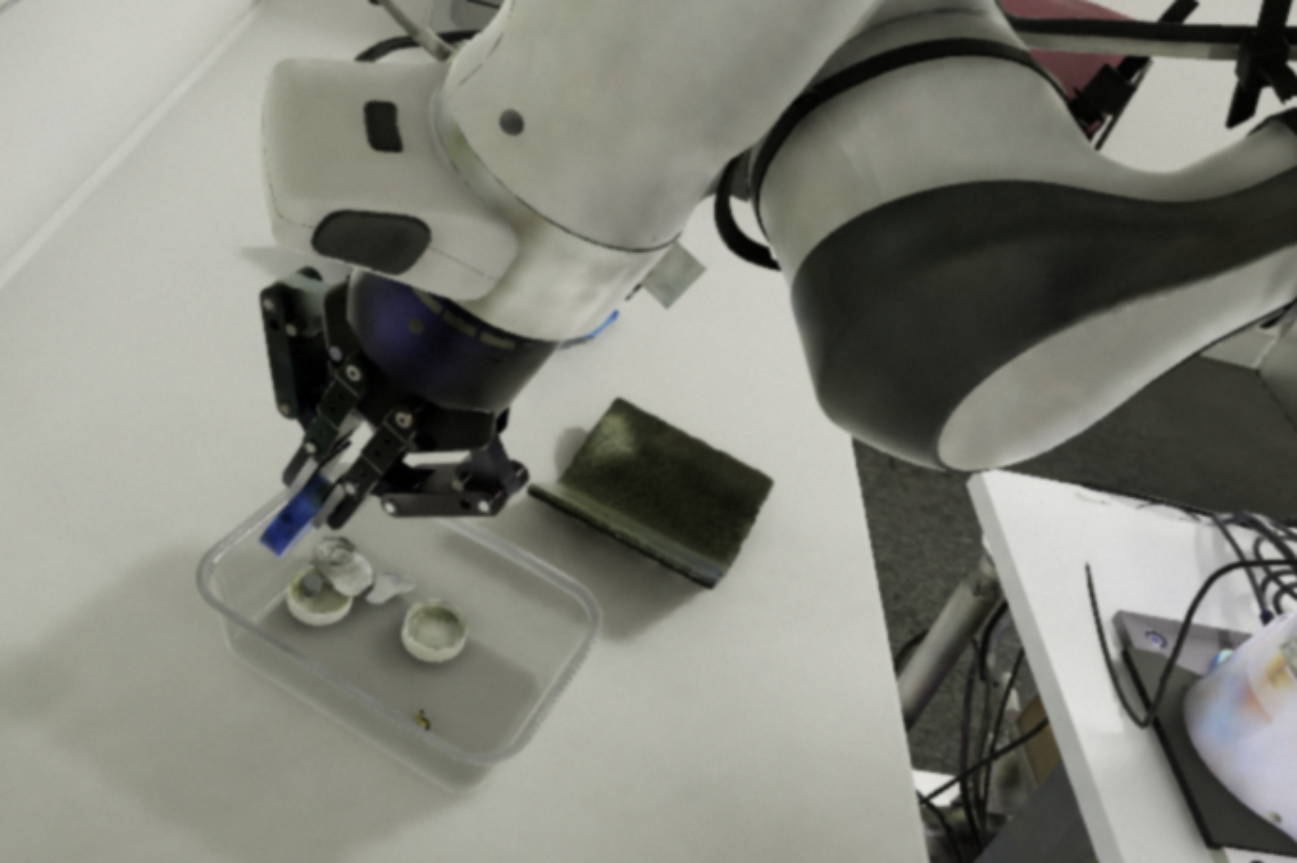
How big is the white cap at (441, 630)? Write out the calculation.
Real span ≈ 3.2 cm
Edges: (403, 630), (467, 630)
Span in the image = 467 - 403 = 64 px
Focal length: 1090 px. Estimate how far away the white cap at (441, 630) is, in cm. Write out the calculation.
Depth = focal length · real span / span in the image = 1090 · 3.2 / 64 = 54.5 cm
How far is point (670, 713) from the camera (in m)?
0.561
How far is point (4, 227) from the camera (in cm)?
68.2
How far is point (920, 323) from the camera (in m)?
0.275
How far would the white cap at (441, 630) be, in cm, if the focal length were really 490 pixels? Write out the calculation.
Depth = focal length · real span / span in the image = 490 · 3.2 / 64 = 24.5 cm
